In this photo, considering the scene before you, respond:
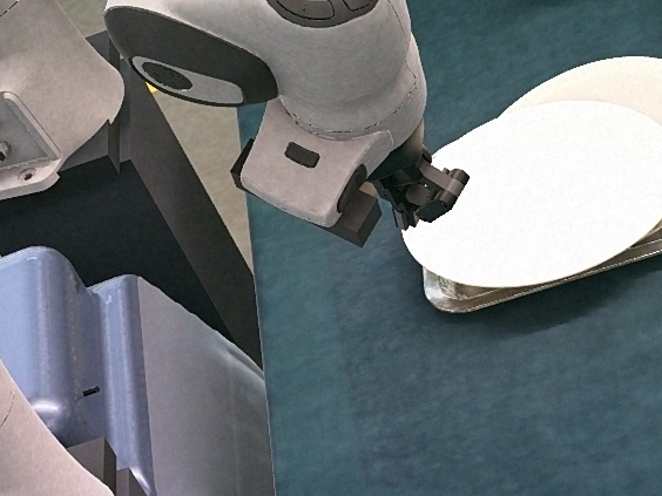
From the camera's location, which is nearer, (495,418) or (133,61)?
(133,61)

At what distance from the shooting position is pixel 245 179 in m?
2.03

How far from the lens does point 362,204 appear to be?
2.04 meters

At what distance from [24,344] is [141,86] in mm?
360

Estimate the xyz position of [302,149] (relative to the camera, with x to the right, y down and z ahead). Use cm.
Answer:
(-1.7, -5.9, 202.0)

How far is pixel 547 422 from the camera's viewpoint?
2.31 meters

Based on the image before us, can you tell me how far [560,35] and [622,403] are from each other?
424mm

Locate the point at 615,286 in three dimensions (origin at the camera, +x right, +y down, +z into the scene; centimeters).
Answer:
(20.2, 2.7, 238.9)

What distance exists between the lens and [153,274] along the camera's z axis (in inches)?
110.62

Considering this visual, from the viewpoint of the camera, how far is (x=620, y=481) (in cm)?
224.7

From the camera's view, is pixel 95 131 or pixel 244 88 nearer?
pixel 244 88

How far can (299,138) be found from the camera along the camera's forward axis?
2.02 meters

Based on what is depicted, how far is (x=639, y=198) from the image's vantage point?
241.6 cm

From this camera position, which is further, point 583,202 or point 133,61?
point 583,202

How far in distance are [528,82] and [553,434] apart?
388mm

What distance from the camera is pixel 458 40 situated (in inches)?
105.16

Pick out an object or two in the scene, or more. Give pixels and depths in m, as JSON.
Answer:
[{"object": "white plate", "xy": [554, 169], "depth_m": 2.481}]

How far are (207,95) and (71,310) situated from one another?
644mm
